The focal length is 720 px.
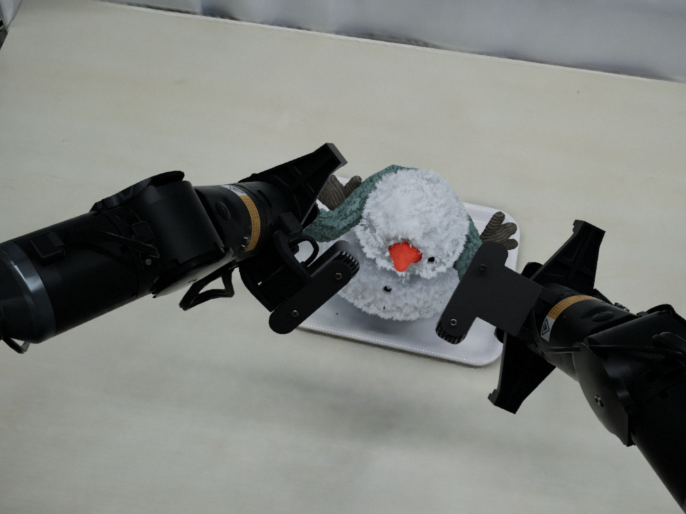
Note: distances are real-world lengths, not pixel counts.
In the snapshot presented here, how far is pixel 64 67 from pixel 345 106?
0.379 m

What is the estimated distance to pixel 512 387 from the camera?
1.881 feet

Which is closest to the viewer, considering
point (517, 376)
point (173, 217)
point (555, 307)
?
point (173, 217)

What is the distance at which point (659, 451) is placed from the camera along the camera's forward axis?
370mm

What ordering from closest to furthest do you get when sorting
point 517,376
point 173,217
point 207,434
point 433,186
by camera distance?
1. point 173,217
2. point 517,376
3. point 433,186
4. point 207,434

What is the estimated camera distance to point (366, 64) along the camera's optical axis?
975 millimetres

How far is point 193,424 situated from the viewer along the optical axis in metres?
0.766

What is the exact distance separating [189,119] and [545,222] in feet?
1.545

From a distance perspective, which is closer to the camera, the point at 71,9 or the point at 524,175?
the point at 524,175

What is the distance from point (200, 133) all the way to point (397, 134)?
25.3 cm

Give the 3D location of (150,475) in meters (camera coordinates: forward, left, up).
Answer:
(0.743, 0.198, -0.224)

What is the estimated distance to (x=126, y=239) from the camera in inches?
14.79

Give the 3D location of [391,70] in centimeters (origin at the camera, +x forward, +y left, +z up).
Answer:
(97.1, -6.5, 25.2)

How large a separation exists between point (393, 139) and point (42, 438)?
21.11 inches

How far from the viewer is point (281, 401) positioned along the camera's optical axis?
77.7cm

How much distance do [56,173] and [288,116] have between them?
11.66 inches

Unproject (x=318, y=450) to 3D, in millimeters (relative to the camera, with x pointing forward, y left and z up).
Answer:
(755, 26, -204)

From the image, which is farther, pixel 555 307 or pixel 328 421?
pixel 328 421

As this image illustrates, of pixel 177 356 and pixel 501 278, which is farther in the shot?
pixel 177 356

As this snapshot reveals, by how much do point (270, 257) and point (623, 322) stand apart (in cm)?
25.5

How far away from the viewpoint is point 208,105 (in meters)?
0.943

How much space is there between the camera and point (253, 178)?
0.575 m

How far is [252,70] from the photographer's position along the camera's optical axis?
96.8 centimetres
